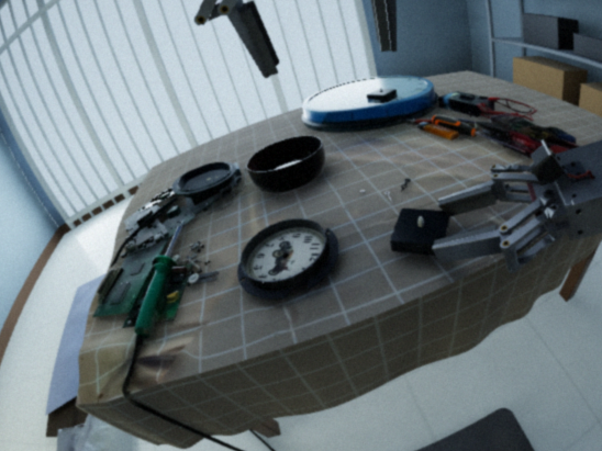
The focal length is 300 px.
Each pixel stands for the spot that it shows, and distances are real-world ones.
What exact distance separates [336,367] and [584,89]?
187.7 centimetres

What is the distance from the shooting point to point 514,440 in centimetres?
40.1

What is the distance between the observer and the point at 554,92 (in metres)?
1.207

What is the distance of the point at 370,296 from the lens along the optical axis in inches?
10.66

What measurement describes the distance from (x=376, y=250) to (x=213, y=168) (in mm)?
416

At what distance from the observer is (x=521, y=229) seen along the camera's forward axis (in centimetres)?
18.6

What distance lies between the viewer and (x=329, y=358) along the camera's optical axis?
0.275m

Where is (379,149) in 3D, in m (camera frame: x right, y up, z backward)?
(0.138, 0.137, -0.508)

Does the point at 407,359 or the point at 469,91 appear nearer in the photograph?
the point at 407,359

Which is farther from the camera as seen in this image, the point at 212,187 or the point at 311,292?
the point at 212,187

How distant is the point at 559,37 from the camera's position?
99.0 cm

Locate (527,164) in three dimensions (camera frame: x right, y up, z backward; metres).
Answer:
(0.344, 0.100, -0.356)

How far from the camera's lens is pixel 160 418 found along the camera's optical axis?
291 mm

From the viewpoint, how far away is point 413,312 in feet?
0.858

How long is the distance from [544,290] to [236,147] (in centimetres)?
74.4

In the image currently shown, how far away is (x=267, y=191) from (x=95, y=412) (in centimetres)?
41.7

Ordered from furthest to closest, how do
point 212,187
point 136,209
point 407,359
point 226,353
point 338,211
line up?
point 136,209, point 212,187, point 338,211, point 407,359, point 226,353
